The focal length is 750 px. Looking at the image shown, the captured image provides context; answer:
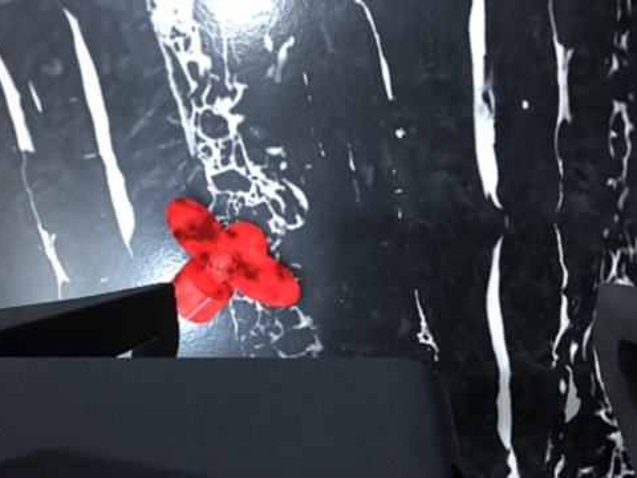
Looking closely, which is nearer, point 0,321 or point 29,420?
point 29,420

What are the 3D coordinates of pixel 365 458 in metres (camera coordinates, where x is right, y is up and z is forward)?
(0.004, -0.019, 0.064)

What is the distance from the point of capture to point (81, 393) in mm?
77

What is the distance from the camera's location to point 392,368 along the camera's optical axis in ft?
0.25

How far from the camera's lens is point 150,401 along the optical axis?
76 millimetres

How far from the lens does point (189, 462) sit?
67 mm

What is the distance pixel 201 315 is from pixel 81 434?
20.3 cm

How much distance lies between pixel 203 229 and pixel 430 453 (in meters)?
0.22

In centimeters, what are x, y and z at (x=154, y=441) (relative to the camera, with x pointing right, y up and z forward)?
(-1.5, -1.9, 7.1)

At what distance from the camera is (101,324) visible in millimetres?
118

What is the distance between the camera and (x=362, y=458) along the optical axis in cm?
6.4

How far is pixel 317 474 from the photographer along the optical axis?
0.06 m

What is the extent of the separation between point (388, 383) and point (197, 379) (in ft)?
0.07

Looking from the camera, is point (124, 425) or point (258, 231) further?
point (258, 231)

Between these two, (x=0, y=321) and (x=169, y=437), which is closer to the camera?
(x=169, y=437)

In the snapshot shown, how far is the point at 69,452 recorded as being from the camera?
0.234ft

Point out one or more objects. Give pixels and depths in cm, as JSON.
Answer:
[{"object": "red toy propeller", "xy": [201, 275], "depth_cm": 27.2}]
